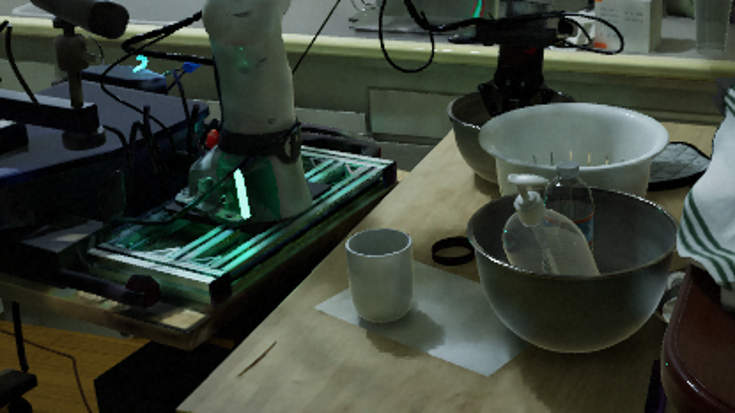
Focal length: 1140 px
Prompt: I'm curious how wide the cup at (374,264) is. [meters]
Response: 0.08

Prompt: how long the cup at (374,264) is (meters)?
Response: 0.12

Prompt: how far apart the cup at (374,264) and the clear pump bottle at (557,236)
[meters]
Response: 0.27

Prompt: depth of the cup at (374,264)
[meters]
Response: 1.38

